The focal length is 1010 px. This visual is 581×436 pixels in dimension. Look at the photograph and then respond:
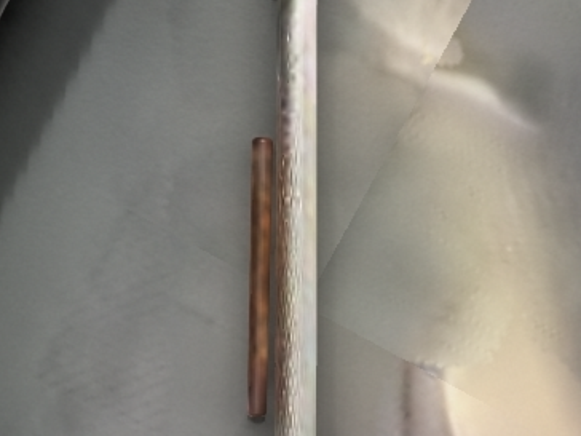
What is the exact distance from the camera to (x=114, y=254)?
0.402 ft

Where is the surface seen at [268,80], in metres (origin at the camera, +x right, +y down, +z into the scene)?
(-0.003, -0.016, 0.123)

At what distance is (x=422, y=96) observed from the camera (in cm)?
12.4

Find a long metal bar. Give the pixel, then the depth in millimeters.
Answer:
(296,158), 119 millimeters

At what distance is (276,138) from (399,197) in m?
0.017

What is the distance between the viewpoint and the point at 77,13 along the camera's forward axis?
12.2 centimetres

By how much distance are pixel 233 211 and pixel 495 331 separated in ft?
0.115

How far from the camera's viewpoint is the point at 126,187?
0.123 meters

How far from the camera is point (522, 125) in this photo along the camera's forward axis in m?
0.124

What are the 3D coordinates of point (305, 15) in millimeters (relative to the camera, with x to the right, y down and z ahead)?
(2, -23, 119)

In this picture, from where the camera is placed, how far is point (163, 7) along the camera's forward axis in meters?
0.123

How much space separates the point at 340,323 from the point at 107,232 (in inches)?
1.19

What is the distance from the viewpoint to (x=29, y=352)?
0.122m

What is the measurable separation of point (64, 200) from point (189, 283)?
0.018 m

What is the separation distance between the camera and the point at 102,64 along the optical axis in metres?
0.122
